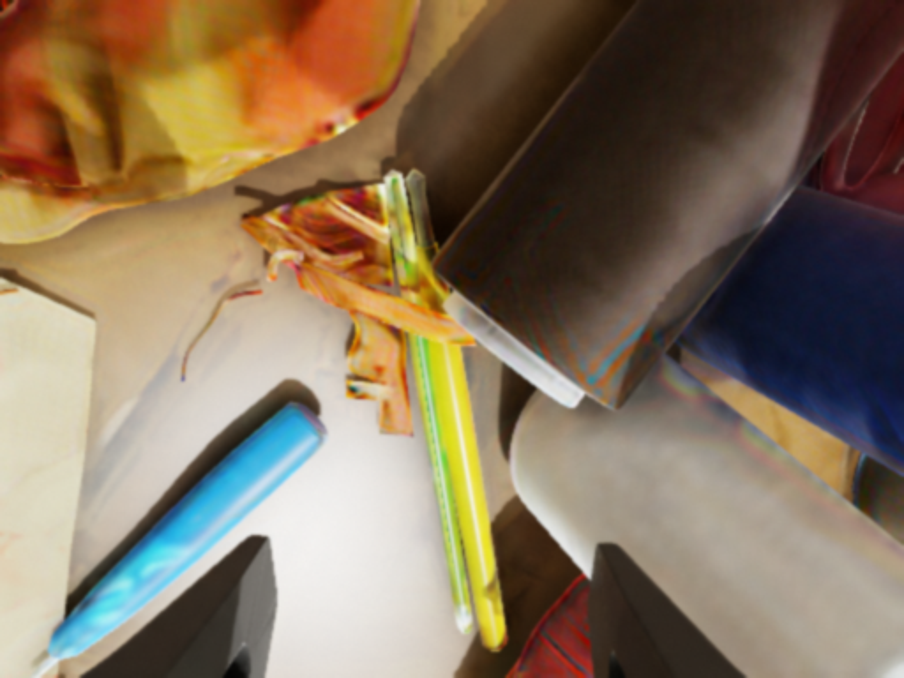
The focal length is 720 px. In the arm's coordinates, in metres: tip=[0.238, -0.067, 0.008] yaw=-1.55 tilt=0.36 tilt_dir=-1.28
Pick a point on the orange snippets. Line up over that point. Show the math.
Orange snippets: at (327, 249)
Spot straight below the gripper: (332, 355)
Error right in the image ≈ 0.000 m
Error up in the image ≈ 0.028 m
Image right, in the arm's axes = (cos(yaw), sin(yaw)) = (cos(-1.55), sin(-1.55)) = (0.021, -1.000)
Image up, in the arm's axes = (-sin(yaw), cos(yaw)) = (1.000, 0.021)
Move = error right × image right + error up × image up = 0.000 × (0.021, -1.000) + 0.028 × (1.000, 0.021) = (0.028, 0.001) m
Target = tip + move = (0.238, -0.067) + (0.028, 0.001) = (0.266, -0.066) m
Length of the move = √(0.028² + 0.001²) = 0.028 m
Lined up to begin with (within 0.02 m)? 0.028 ≥ 0.02, so no
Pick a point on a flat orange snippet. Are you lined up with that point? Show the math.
Flat orange snippet: at (375, 343)
Spot straight below the gripper: (332, 355)
Error right in the image ≈ 0.010 m
Error up in the image ≈ 0.004 m
Image right, in the arm's axes = (cos(yaw), sin(yaw)) = (cos(-1.55), sin(-1.55)) = (0.021, -1.000)
Image up, in the arm's axes = (-sin(yaw), cos(yaw)) = (1.000, 0.021)
Move = error right × image right + error up × image up = 0.010 × (0.021, -1.000) + 0.004 × (1.000, 0.021) = (0.004, -0.010) m
Target = tip + move = (0.238, -0.067) + (0.004, -0.010) = (0.242, -0.077) m
Length of the move = √(0.004² + (-0.010)²) = 0.011 m
Lined up (within 0.02 m)? 0.011 < 0.02, so yes
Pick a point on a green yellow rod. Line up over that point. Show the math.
Green yellow rod: at (435, 436)
Spot straight below the gripper: (332, 355)
Error right in the image ≈ 0.025 m
Error up in the image ≈ -0.025 m
Image right, in the arm's axes = (cos(yaw), sin(yaw)) = (cos(-1.55), sin(-1.55)) = (0.021, -1.000)
Image up, in the arm's axes = (-sin(yaw), cos(yaw)) = (1.000, 0.021)
Move = error right × image right + error up × image up = 0.025 × (0.021, -1.000) + (-0.025) × (1.000, 0.021) = (-0.024, -0.026) m
Target = tip + move = (0.238, -0.067) + (-0.024, -0.026) = (0.214, -0.093) m
Length of the move = √((-0.024)² + (-0.026)²) = 0.035 m
Lined up to begin with (within 0.02 m)? 0.035 ≥ 0.02, so no
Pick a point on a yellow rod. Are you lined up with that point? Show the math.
Yellow rod: at (474, 548)
Spot straight below the gripper: (332, 355)
Error right in the image ≈ 0.037 m
Error up in the image ≈ -0.061 m
Image right, in the arm's axes = (cos(yaw), sin(yaw)) = (cos(-1.55), sin(-1.55)) = (0.021, -1.000)
Image up, in the arm's axes = (-sin(yaw), cos(yaw)) = (1.000, 0.021)
Move = error right × image right + error up × image up = 0.037 × (0.021, -1.000) + (-0.061) × (1.000, 0.021) = (-0.060, -0.038) m
Target = tip + move = (0.238, -0.067) + (-0.060, -0.038) = (0.178, -0.105) m
Length of the move = √((-0.060)² + (-0.038)²) = 0.071 m
Lined up (within 0.02 m)? 0.071 ≥ 0.02, so no
